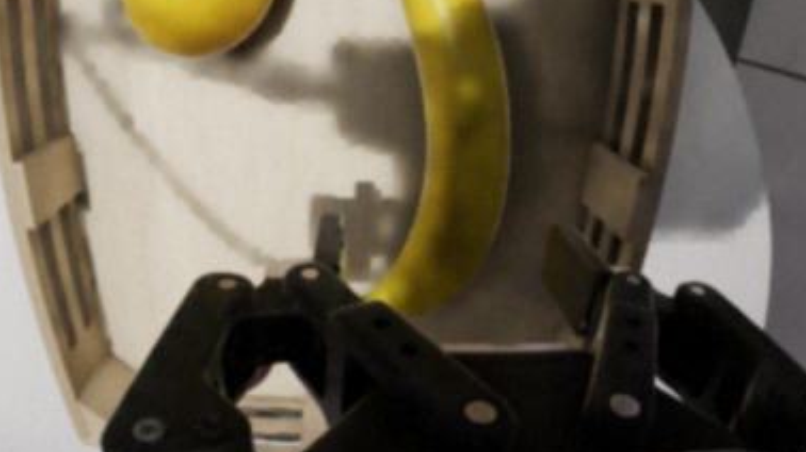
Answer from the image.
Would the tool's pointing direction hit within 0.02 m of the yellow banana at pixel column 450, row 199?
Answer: yes
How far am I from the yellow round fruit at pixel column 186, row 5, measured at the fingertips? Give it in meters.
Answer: 0.12
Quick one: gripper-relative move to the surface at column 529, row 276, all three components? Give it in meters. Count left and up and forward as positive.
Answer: [-0.06, -0.06, 0.07]
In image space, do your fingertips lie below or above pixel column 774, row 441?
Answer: above
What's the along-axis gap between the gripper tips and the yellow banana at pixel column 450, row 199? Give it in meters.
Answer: 0.04
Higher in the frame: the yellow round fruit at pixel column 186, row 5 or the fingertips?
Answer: the yellow round fruit at pixel column 186, row 5
